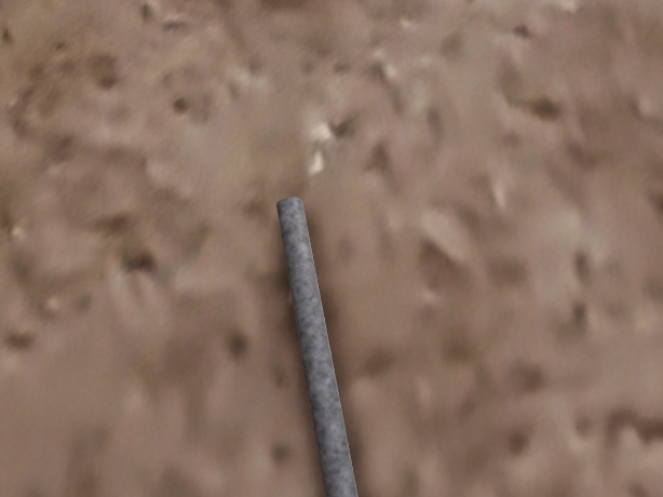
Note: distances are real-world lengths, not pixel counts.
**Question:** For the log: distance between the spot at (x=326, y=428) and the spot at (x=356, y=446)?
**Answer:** 0.5 inches.

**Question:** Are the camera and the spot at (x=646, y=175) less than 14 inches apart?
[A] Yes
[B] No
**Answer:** A

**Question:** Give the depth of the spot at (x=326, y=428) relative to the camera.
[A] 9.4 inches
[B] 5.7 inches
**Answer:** B

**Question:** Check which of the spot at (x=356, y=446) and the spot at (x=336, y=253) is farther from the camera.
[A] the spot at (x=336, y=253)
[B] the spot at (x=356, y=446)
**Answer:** A

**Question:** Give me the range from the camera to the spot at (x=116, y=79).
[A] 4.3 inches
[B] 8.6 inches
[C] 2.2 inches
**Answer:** B

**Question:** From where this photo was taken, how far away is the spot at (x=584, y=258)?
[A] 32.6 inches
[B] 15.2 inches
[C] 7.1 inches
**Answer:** C

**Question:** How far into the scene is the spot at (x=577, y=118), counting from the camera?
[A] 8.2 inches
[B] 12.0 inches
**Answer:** A

